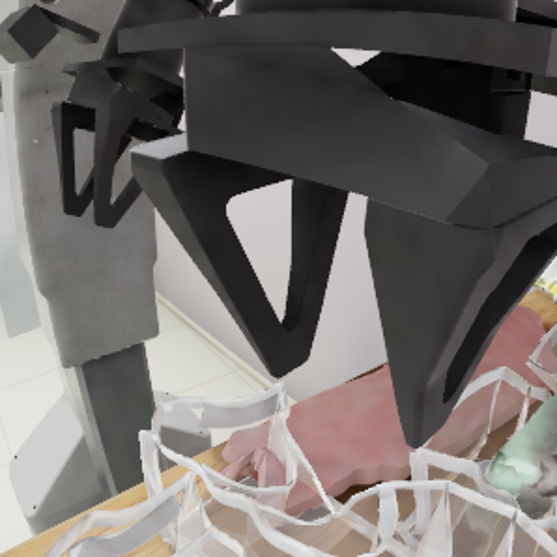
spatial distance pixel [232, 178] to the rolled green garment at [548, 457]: 18.4 cm
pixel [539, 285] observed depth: 58.3 cm
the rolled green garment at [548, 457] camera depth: 20.4 cm
